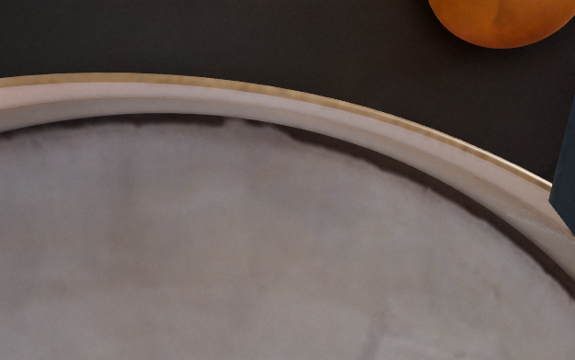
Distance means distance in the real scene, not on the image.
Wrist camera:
[request] How far is point column 197, row 224 located from point column 356, row 97? Tell me briefly.
[reply] About 6.2 centimetres, straight-line.
[request] In this picture, how far from the camera is point column 553, row 67? Answer in a sentence.
[reply] Point column 553, row 67 sits about 19.8 centimetres away.
[request] please estimate depth for point column 356, row 97
Tell me briefly.
[reply] Approximately 19.1 centimetres.
[request] Tell me the distance from the viewpoint to point column 333, row 41. Tell me briefly.
[reply] Close to 18.9 centimetres.
[request] What's the camera's distance to point column 256, row 162? Tell me briefly.
[reply] Approximately 17.2 centimetres.
[request] how far away is point column 448, row 268 from point column 432, row 118
Tell me briefly.
[reply] Somewhere around 4.6 centimetres.
[request] Measure the straight-line distance from point column 333, row 41 to point column 553, row 67. Answer in a sentence.
[reply] The distance is about 7.0 centimetres.
